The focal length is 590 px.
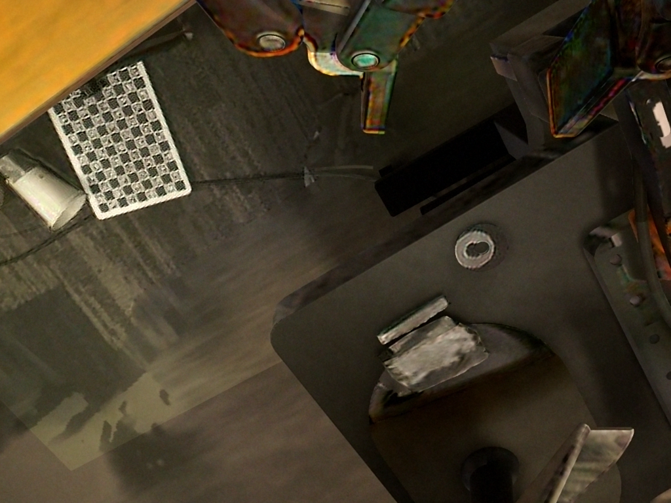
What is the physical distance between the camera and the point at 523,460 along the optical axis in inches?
13.05

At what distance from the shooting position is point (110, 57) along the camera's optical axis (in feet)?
0.753

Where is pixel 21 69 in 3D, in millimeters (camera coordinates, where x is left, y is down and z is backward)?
(122, -71, -229)

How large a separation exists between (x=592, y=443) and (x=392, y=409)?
0.403 feet

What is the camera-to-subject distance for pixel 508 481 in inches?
12.46

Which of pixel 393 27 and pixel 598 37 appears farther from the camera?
pixel 598 37

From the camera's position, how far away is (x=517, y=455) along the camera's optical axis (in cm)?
33.0

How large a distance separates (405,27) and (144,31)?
154 millimetres

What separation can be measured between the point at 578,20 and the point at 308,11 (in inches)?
2.83

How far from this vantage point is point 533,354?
305 millimetres

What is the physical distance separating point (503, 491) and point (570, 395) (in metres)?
0.062

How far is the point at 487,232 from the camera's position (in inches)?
10.98

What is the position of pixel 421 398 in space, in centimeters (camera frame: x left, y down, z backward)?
(-4.6, 7.8, -31.4)

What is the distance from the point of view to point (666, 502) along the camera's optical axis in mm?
215

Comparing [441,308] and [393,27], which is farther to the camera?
[441,308]

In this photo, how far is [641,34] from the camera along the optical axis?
0.110 m

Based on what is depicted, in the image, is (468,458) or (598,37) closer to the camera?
(598,37)
